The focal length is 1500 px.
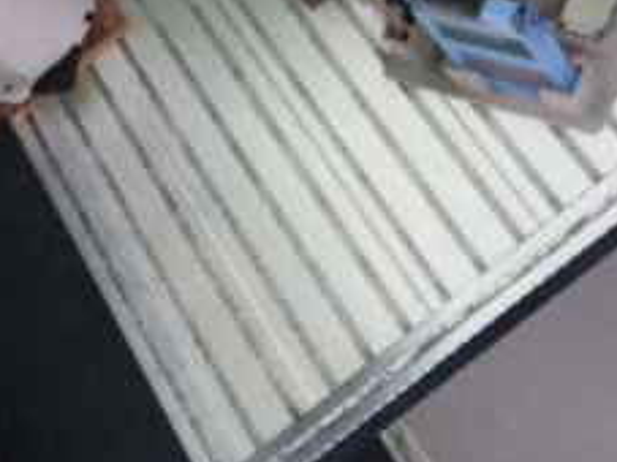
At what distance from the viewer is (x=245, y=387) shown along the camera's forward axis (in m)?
1.31

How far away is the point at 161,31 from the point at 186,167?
16.9cm

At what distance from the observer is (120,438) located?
2352mm

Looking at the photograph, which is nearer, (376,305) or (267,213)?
(376,305)

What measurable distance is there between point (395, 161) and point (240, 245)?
0.16 meters

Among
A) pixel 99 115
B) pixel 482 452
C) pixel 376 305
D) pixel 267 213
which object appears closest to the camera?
pixel 376 305

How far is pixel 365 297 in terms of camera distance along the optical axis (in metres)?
1.29

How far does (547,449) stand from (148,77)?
74.5 centimetres

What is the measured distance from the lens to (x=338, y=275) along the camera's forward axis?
1.31 meters

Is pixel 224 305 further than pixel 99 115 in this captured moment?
No

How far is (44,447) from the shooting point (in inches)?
94.85

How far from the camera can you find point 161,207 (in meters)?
1.42

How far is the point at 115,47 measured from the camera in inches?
59.67

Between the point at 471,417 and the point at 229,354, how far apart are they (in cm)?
69.2

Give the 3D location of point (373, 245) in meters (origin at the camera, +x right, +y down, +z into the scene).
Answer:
(0.057, 0.013, 1.304)

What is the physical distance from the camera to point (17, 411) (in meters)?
2.46

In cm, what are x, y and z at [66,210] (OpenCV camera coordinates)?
(-23.3, -2.0, 146.9)

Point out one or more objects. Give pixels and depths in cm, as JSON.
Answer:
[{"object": "hard drive", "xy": [471, 39], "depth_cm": 120.9}]
